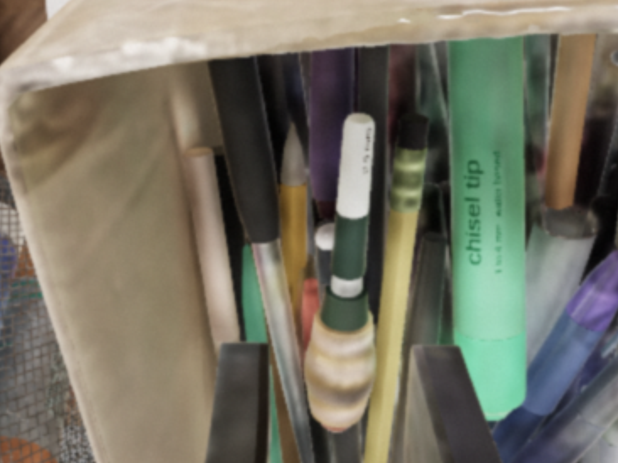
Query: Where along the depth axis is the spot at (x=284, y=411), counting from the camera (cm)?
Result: Relative to the camera, the spot at (x=284, y=411) sits at a depth of 30.0 centimetres.
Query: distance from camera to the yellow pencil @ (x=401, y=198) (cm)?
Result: The camera sees the yellow pencil @ (x=401, y=198) at a depth of 19.8 centimetres.
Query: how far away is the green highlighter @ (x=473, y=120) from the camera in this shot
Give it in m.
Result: The green highlighter @ (x=473, y=120) has a depth from the camera of 0.191 metres.
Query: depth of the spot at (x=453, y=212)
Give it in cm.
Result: In camera coordinates, the spot at (x=453, y=212) has a depth of 20.3 centimetres.
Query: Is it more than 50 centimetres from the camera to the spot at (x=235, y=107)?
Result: no
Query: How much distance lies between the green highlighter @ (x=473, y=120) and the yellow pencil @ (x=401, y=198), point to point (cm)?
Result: The green highlighter @ (x=473, y=120) and the yellow pencil @ (x=401, y=198) sit about 2.4 centimetres from each other.
